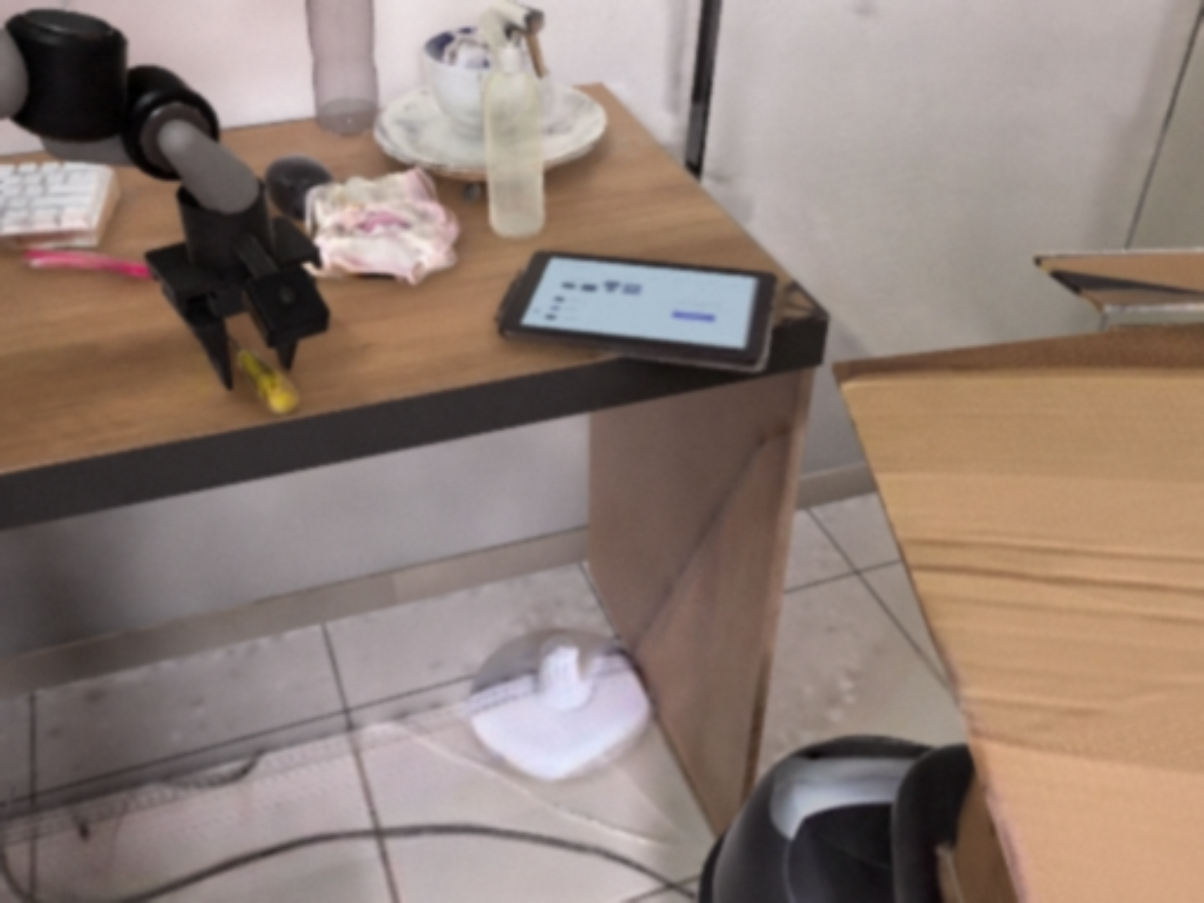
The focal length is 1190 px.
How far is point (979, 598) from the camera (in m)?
0.421
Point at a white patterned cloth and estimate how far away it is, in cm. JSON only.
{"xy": [358, 226], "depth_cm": 100.7}
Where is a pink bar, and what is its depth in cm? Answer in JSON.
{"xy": [102, 264], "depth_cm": 99.7}
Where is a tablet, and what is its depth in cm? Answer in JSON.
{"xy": [549, 309], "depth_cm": 94.0}
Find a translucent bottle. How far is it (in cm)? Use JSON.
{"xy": [523, 201], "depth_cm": 102.9}
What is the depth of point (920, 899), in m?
0.819
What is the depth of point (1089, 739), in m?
0.368
